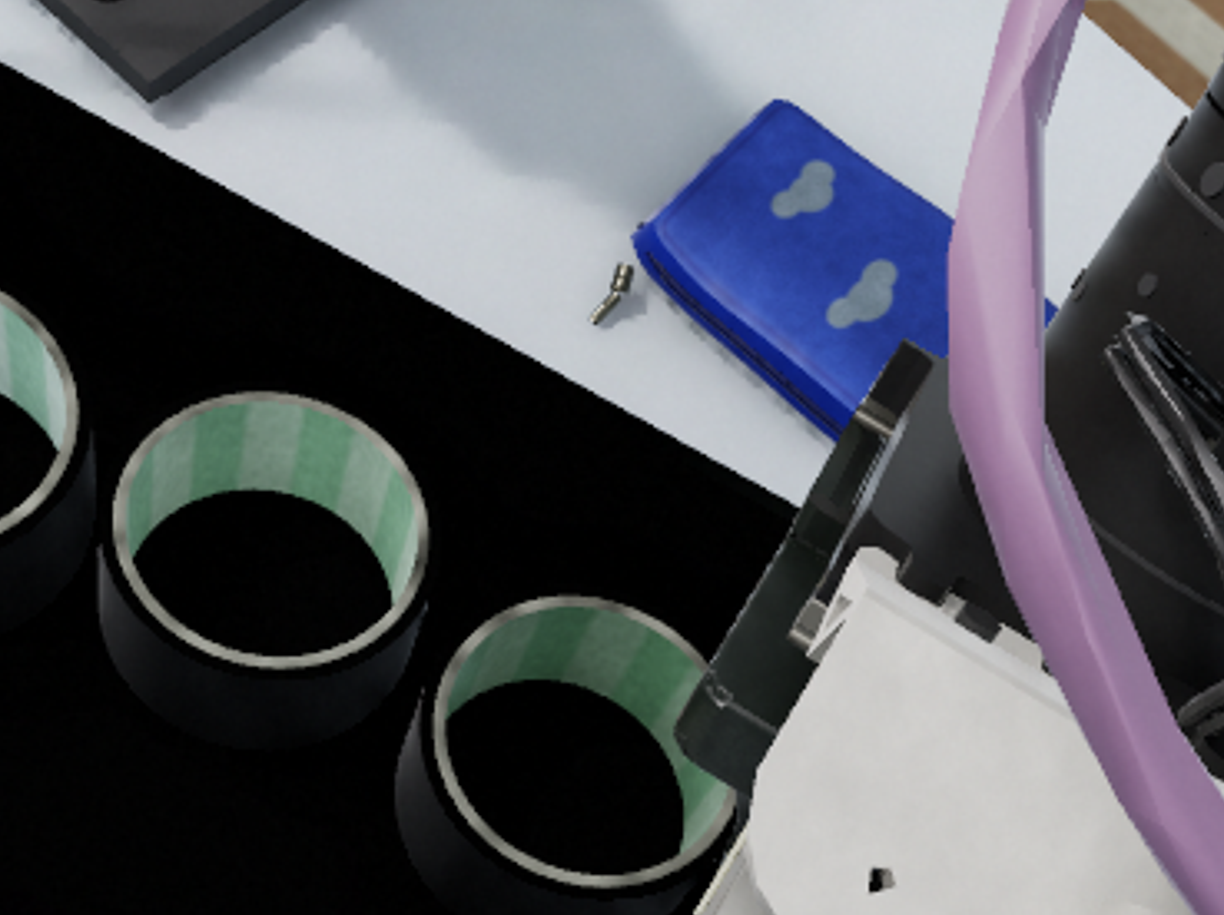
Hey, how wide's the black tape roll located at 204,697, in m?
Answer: Approximately 0.086 meters.
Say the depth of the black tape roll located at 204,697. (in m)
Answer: Approximately 0.507 meters.
